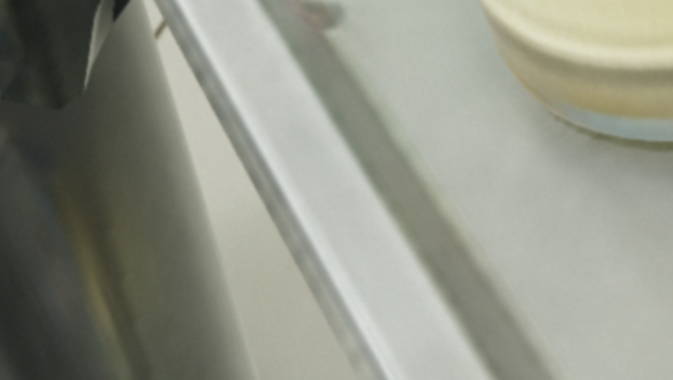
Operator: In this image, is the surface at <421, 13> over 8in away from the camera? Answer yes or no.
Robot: yes
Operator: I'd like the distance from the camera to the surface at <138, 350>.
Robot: 49.2in
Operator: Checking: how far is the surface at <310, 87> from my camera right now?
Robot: 14.8in
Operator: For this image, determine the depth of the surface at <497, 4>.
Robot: 13.7in
